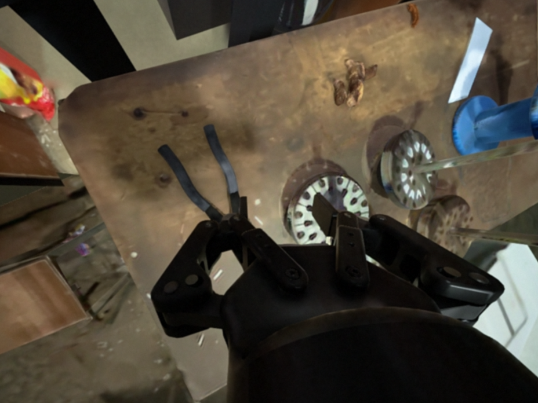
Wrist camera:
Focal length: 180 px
**what's the in-plane offset to the spot at pixel <509, 235> from the tool tip's line
Answer in inches. Roughly is fine.**
Go 16 inches right and 4 inches down.

**How far is it, along the gripper's heading, from the fingertips to the snips at <183, 174>? Answer in inches. Roughly is fine.**
Roughly 4 inches ahead of the tips.

**The snips at <183, 174> right of the gripper? Answer yes or no.**
no

**The spot at pixel <362, 196> right of the gripper? Answer yes or no.**
yes

**How far is the spot at pixel <348, 200> laterally from where the fingertips are? Answer in inches. Roughly is fine.**
Close to 6 inches right.

